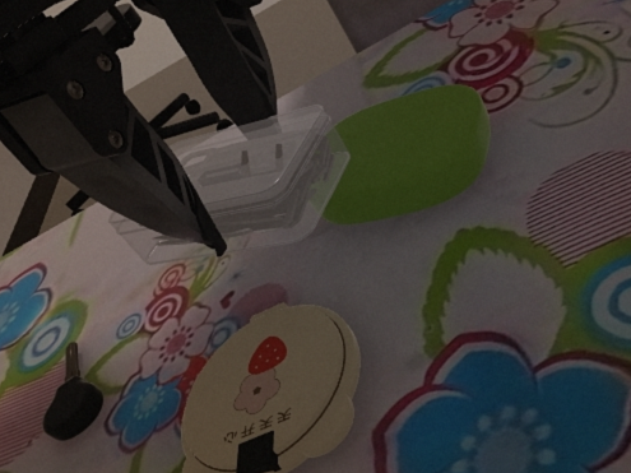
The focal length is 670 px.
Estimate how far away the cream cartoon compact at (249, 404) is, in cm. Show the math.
True size ≈ 7.7 cm
Edge pixels: (181, 440), (359, 348)
Size in the image = √((359 - 181)² + (440 - 348)²) = 200 px
Distance = focal length × true size / size in the image = 670 × 7.7 / 200 = 25.8 cm
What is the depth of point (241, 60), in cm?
26.5
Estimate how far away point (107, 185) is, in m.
0.216
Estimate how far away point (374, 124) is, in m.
0.335
